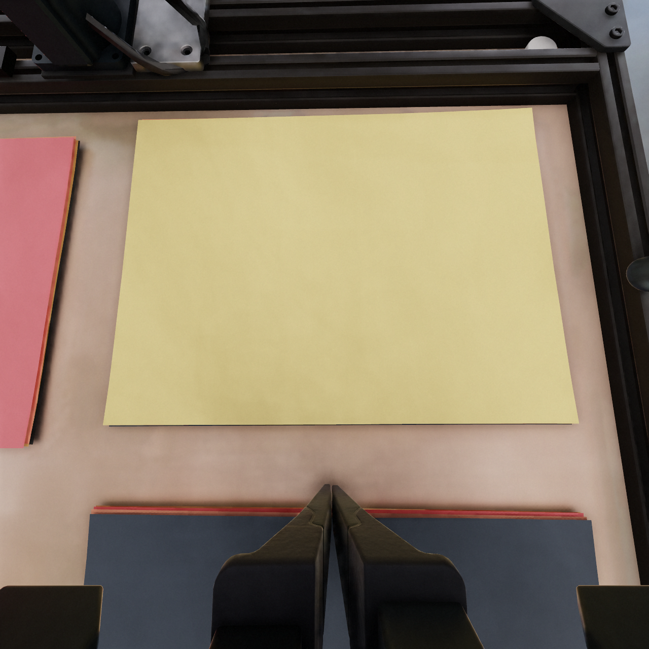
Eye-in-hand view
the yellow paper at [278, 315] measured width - 30 centimeters.
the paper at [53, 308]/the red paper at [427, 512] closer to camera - The red paper.
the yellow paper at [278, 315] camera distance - 14 centimeters.
